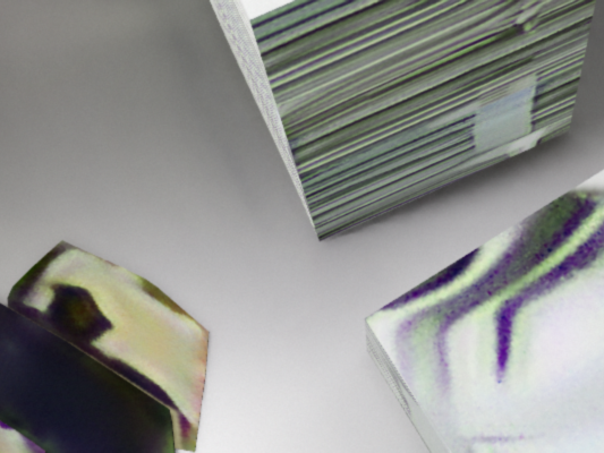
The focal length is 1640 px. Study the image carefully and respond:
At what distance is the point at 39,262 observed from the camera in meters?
0.975

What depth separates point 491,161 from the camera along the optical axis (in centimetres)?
95.7

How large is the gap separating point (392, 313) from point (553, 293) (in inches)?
3.11

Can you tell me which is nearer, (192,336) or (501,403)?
(501,403)

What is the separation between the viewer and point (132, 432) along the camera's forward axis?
936mm

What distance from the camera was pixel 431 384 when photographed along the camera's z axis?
785mm

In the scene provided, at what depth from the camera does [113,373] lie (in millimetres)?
946

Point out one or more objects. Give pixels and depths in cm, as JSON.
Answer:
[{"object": "black band", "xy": [61, 408], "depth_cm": 94.4}, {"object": "cream patterned block", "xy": [156, 357], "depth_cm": 95.1}]

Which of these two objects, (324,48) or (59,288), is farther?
(59,288)

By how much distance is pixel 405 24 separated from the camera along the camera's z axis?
706mm

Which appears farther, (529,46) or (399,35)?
(529,46)

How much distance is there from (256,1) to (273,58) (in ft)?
0.154

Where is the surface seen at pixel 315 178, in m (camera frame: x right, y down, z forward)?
(0.007, -0.025, 0.851)

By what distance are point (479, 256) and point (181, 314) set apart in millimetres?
217

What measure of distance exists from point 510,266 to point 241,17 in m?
0.202

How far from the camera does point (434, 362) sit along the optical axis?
2.591 feet

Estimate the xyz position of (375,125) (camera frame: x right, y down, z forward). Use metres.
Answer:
(0.036, -0.050, 0.812)

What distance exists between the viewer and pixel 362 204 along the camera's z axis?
0.928 metres
